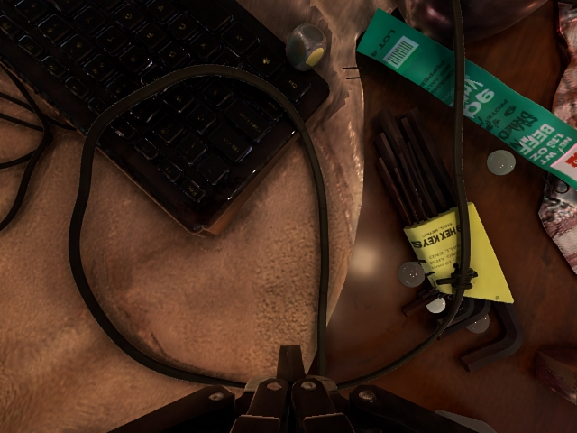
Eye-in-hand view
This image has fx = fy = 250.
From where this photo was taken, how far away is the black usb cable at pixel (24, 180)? ~0.164 meters
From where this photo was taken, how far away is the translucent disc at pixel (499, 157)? ~0.189 meters
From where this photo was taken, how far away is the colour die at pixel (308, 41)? ~0.156 meters
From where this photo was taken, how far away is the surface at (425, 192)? ~0.172 meters
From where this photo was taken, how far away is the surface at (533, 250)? ~0.193 meters
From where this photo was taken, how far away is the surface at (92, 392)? ~0.160 meters
